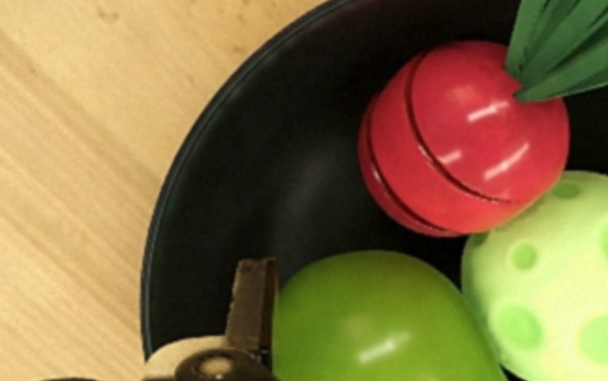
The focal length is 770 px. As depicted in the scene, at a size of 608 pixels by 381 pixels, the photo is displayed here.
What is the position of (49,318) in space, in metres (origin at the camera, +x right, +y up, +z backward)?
(-0.082, -0.041, -0.256)

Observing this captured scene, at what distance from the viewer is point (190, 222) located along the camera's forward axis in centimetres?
21.2

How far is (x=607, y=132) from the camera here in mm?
236

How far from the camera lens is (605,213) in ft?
0.660

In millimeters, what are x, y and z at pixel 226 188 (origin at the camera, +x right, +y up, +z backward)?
(-22, 1, -225)

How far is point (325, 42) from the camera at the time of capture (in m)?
0.205

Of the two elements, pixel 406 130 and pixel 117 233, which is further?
pixel 117 233

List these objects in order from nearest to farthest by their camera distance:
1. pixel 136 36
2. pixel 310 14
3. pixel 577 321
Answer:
pixel 310 14 < pixel 577 321 < pixel 136 36

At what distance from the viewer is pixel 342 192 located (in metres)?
0.249

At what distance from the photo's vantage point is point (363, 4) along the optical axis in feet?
0.613

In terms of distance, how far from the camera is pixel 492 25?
0.216 metres

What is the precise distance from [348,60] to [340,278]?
63 mm

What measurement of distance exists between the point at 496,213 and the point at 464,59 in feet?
0.134

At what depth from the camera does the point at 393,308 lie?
0.201m

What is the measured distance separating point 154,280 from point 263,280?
0.059 metres

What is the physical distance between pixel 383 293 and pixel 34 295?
119 mm

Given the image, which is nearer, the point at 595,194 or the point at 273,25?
the point at 595,194
